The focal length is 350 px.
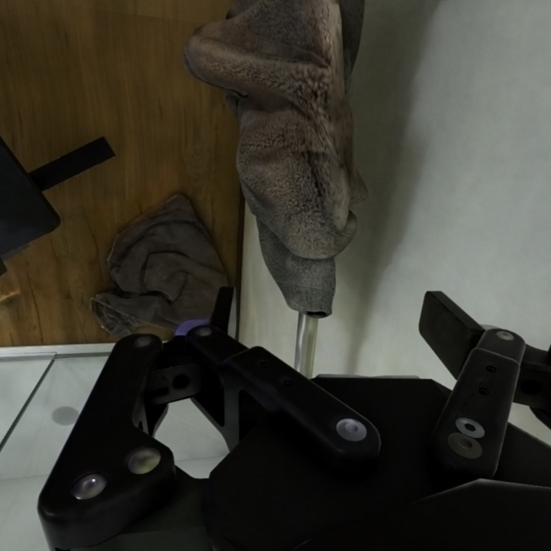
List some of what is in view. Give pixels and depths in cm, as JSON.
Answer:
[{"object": "grey brown towel", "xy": [177, 260], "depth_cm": 134.1}]

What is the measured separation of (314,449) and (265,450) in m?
0.01

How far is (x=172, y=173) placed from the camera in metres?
1.29

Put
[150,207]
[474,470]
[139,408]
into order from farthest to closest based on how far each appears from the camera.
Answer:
1. [150,207]
2. [139,408]
3. [474,470]

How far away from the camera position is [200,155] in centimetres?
128.6

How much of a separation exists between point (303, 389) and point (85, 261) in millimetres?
1469

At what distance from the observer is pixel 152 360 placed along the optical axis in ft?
0.33

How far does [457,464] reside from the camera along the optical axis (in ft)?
0.22

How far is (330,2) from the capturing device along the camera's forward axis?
18.4 centimetres

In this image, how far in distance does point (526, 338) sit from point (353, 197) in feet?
0.45

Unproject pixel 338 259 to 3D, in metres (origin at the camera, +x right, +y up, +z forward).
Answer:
(0.079, 0.021, 0.444)

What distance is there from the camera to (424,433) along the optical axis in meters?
0.08

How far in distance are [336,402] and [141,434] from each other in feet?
0.14

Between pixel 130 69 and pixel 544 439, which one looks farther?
pixel 130 69

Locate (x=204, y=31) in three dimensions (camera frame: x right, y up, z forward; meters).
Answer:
(-0.073, 0.249, 0.356)

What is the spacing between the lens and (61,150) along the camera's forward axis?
3.890ft

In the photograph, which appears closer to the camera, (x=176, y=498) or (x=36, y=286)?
(x=176, y=498)

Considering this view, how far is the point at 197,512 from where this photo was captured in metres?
0.07
